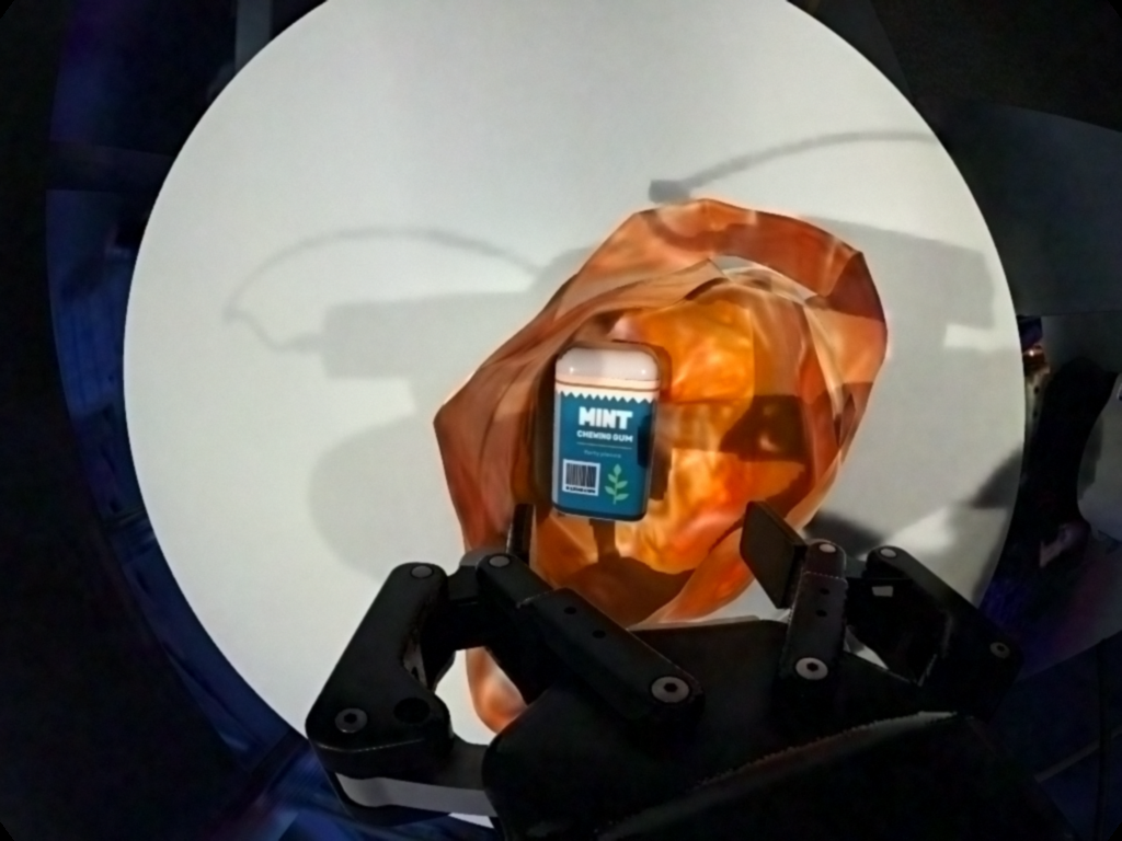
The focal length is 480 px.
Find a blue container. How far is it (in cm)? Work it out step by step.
Location: (586, 383)
Endpoints: (598, 518), (610, 341)
Span in the image = √((610 − 598)² + (518 − 341)²) = 177 px
Actual span ≈ 9.8 cm
Depth = focal length × actual span ÷ span in the image = 480 × 9.8 ÷ 177 = 26.6 cm
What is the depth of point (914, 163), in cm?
21.0
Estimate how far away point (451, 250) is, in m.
0.290
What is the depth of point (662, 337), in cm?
26.3
